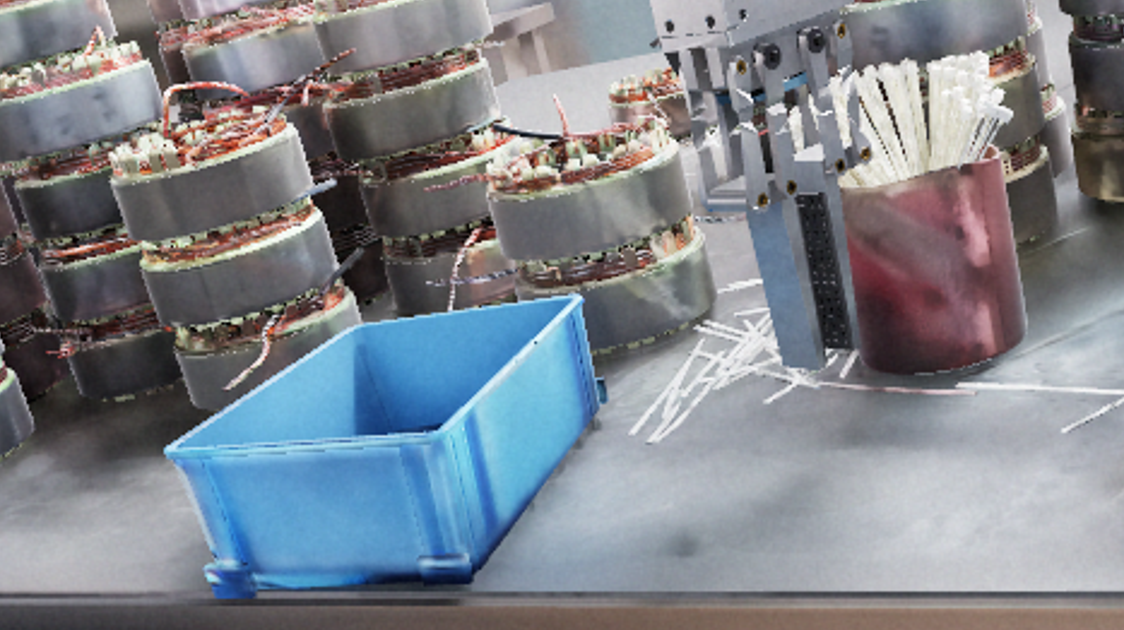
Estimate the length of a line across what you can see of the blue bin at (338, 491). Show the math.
Real size ≈ 19.6 cm
Opposite edges: (183, 486), (584, 430)
Size in pixels = √((584 - 183)² + (486 - 430)²) = 405 px
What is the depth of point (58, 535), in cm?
82.9
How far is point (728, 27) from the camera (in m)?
0.59
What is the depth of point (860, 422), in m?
0.70
